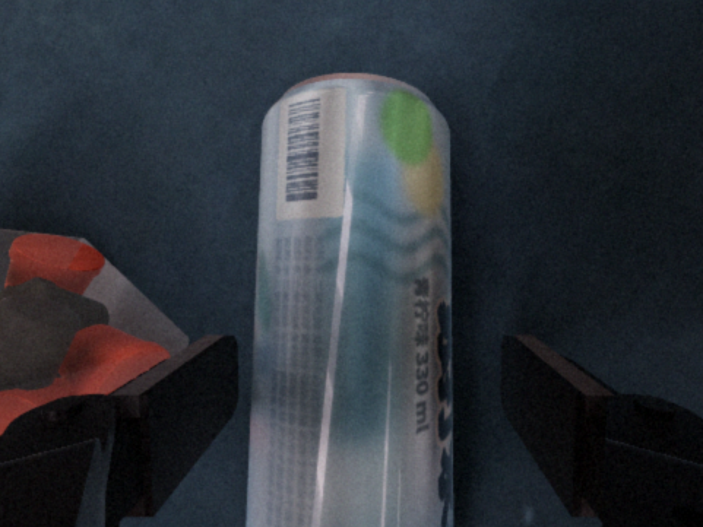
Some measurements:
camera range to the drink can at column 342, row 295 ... 81 millimetres
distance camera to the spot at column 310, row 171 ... 84 millimetres
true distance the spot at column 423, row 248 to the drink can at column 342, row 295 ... 23 millimetres
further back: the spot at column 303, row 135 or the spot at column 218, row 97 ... the spot at column 218, row 97
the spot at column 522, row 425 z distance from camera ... 83 millimetres
